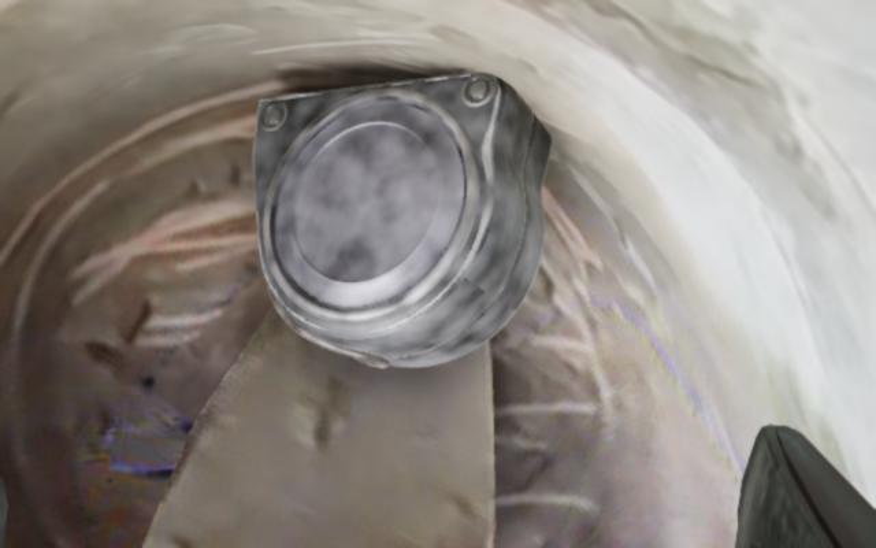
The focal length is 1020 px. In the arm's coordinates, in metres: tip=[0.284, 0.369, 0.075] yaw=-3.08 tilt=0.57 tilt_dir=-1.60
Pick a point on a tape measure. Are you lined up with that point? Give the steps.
Tape measure: pixel (411, 167)
Spot straight below the gripper: (368, 290)
Gap right in the picture: about 0.010 m
Gap up in the picture: about 0.026 m
Picture right, in the arm's axes = (cos(yaw), sin(yaw)) = (cos(-3.08), sin(-3.08)) = (-0.998, -0.062)
Picture up, in the arm's axes = (-sin(yaw), cos(yaw)) = (0.062, -0.998)
Move = gap right * picture right + gap up * picture up = 0.010 * (-0.998, -0.062) + 0.026 * (0.062, -0.998) = (-0.008, -0.027) m
Target = tip + move = (0.284, 0.369) + (-0.008, -0.027) = (0.276, 0.342) m
Distance to move = sqrt((-0.008)^2 + (-0.027)^2) = 0.028 m
Lined up (within 0.02 m)? 0.028 >= 0.02, so no
